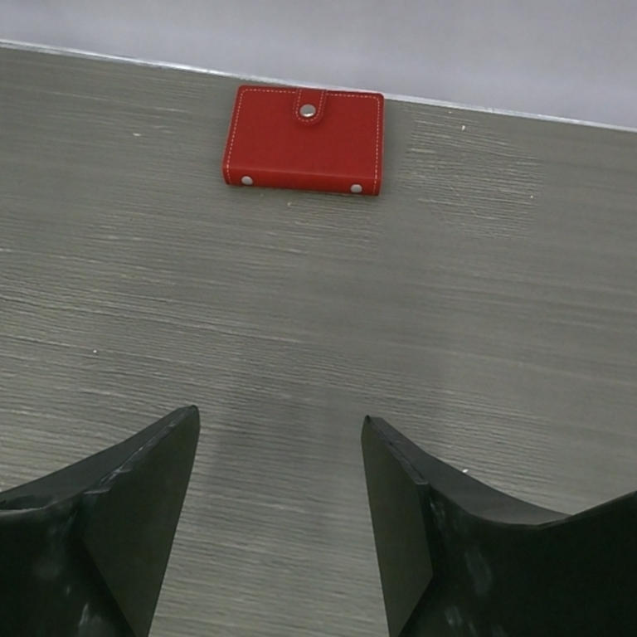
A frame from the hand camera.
The camera is separated from the red card holder at (278, 135) by 295 millimetres.
The surface at (61, 284) has a depth from the camera of 274 millimetres.
Looking through the camera, the surface at (244, 7) is about 332 millimetres away.
From the viewpoint of this photo, the surface at (218, 347) is 258 millimetres away.
From where the picture was taken, the surface at (70, 395) is about 247 millimetres away.
Relative to the camera, the surface at (556, 103) is deeper than the surface at (264, 448) by 120 millimetres.
Measured from the camera, the surface at (261, 474) is 231 millimetres away.
